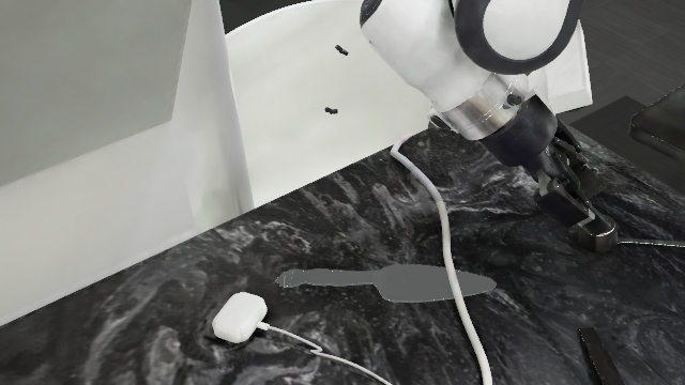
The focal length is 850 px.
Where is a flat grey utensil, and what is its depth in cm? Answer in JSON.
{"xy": [414, 281], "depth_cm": 92.7}
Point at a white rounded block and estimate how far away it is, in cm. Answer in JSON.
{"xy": [245, 312], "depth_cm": 88.3}
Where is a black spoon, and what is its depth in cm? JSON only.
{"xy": [594, 352], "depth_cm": 82.8}
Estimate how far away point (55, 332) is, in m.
0.91
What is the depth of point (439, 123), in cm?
91.8
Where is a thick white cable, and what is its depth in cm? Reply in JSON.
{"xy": [461, 305], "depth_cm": 88.5}
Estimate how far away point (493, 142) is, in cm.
85.4
